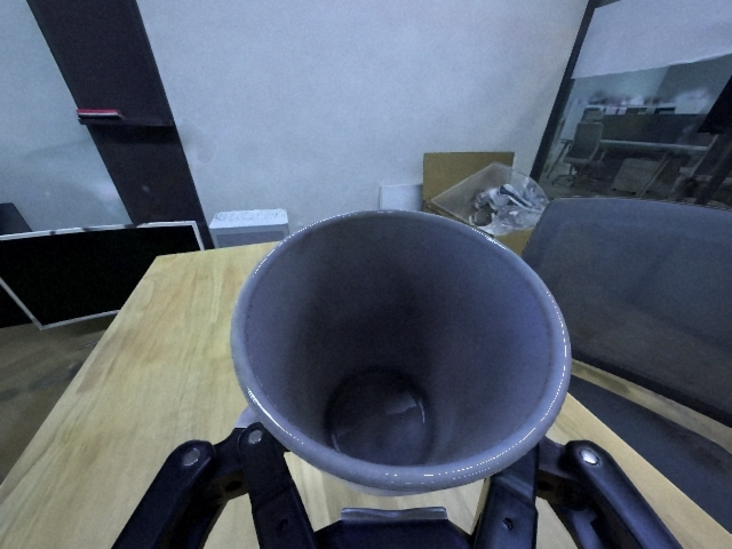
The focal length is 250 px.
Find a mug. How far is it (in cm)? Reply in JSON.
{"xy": [414, 347], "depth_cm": 14.7}
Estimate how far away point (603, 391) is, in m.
0.54
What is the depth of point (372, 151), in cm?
151.0
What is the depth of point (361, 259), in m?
0.11
